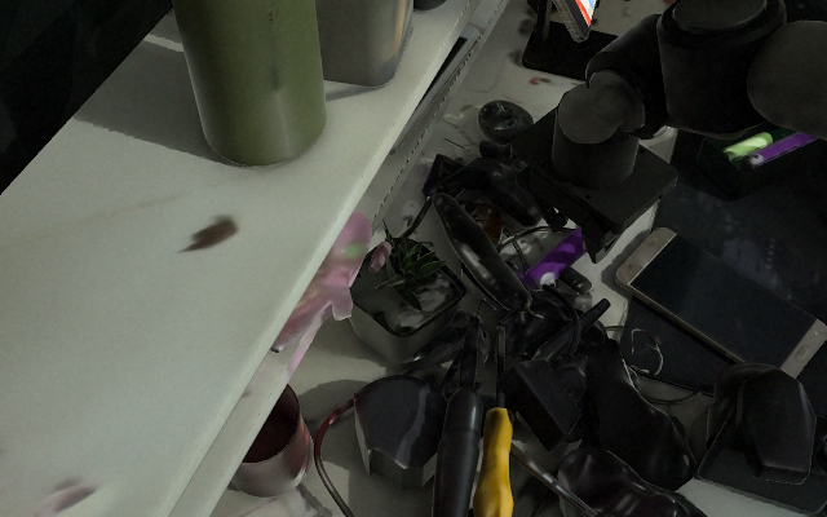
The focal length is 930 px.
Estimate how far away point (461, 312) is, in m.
0.688
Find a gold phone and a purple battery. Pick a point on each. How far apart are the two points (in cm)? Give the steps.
Gold phone: at (746, 318), depth ~ 69.5 cm
Purple battery: at (539, 275), depth ~ 70.8 cm
Difference across the image ~ 15.6 cm
Depth difference = 70.8 - 69.5 = 1.3 cm
Total distance = sqrt(difference across the image**2 + depth difference**2) = sqrt(15.6**2 + 1.3**2) = 15.7 cm
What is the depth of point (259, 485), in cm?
59.9
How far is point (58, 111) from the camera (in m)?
0.589
